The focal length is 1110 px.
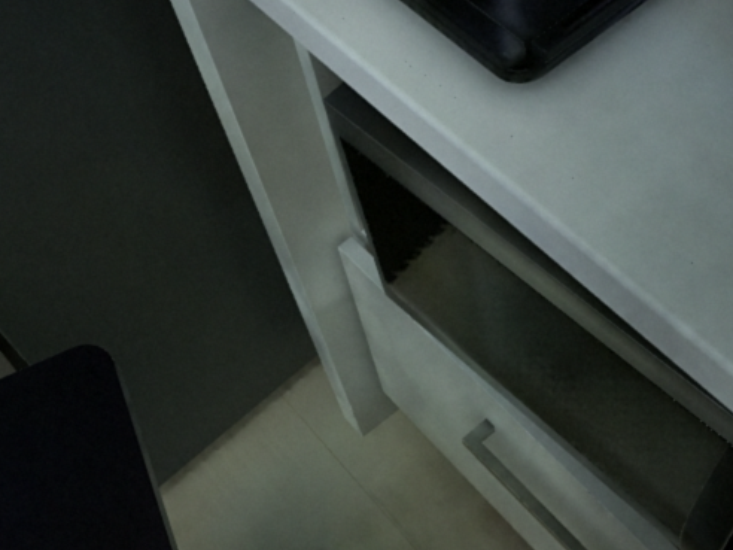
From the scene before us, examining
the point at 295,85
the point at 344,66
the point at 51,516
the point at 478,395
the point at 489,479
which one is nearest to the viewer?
the point at 51,516

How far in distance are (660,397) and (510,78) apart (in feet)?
0.707

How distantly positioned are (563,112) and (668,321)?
0.142 meters

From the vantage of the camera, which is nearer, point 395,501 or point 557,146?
point 557,146

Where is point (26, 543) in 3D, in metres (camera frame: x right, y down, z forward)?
(-0.183, 0.144, 0.585)

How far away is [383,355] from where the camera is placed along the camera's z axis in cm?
127.7

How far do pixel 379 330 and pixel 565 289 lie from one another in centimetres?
54.5

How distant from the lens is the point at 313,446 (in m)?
1.491

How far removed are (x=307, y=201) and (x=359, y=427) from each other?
484 millimetres

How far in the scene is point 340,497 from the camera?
1447 mm

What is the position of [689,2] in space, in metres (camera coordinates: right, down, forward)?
(0.189, -0.160, 0.659)

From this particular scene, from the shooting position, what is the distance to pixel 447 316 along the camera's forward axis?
0.922m

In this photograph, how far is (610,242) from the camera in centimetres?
58.3

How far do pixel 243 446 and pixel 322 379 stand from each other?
14.3 cm

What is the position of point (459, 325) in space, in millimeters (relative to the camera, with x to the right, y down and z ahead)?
(77, 42, 914)

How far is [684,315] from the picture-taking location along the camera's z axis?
554 millimetres

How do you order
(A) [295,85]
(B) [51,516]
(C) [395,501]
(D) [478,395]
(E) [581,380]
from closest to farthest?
(B) [51,516], (E) [581,380], (A) [295,85], (D) [478,395], (C) [395,501]

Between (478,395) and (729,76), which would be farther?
(478,395)

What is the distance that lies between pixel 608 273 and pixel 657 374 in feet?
0.380

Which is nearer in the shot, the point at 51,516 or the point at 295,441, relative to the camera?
the point at 51,516

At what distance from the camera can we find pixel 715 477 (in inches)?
26.42

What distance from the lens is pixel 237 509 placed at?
1461mm

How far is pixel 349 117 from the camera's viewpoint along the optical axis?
0.772 m
